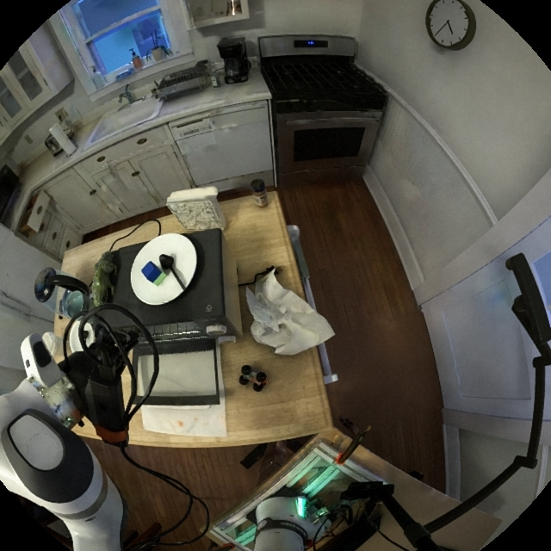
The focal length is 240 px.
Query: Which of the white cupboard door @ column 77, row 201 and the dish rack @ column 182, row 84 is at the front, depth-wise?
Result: It looks like the dish rack is nearer.
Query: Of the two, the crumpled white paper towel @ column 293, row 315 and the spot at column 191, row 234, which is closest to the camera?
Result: The spot at column 191, row 234.
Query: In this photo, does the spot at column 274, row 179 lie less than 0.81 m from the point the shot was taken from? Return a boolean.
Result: False
